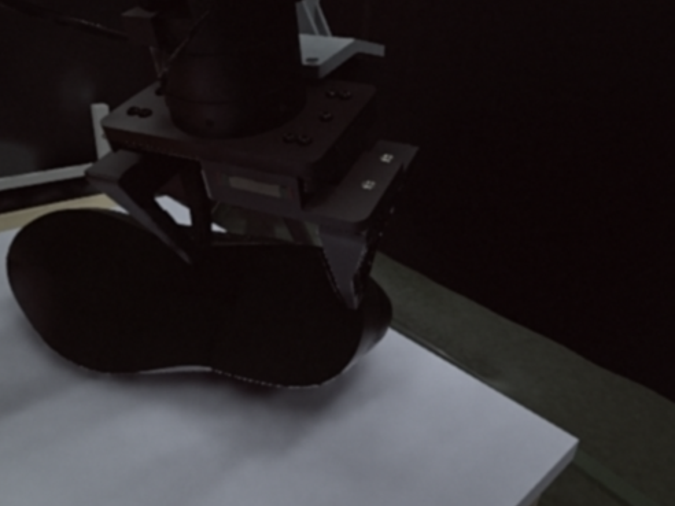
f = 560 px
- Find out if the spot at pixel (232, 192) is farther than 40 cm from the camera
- no
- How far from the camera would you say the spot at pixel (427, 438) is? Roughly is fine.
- Close to 34 cm.
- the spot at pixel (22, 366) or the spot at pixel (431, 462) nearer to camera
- The spot at pixel (431, 462) is nearer.
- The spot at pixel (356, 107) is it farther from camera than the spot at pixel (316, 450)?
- no
